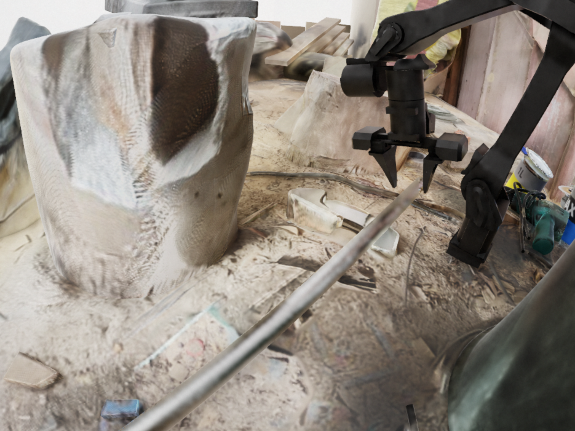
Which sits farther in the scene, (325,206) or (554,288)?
(325,206)

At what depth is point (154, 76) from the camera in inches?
9.21

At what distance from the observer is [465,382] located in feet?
0.83

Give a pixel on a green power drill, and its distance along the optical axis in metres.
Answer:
(553, 223), 0.480 metres

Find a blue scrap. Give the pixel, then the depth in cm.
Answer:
(130, 410), 22.7 cm

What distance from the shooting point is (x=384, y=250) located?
42.9 centimetres

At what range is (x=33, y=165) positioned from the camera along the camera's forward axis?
261 millimetres

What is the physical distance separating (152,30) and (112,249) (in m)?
0.22

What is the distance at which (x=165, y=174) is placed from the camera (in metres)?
0.28

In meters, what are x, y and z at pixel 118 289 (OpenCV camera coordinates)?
(-0.191, 0.082, 0.316)

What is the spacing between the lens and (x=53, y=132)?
0.754 ft

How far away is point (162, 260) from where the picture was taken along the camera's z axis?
0.33 m

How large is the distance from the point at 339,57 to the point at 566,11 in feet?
4.16

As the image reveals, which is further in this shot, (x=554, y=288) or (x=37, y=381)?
(x=37, y=381)

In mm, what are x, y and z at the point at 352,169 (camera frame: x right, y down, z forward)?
(137, -98, 656)

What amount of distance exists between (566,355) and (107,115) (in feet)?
1.29

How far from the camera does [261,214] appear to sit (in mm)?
519

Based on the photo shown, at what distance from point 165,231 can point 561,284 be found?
362 millimetres

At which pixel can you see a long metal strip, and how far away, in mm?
(288,313), 297 mm

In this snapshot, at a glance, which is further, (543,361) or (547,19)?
(547,19)
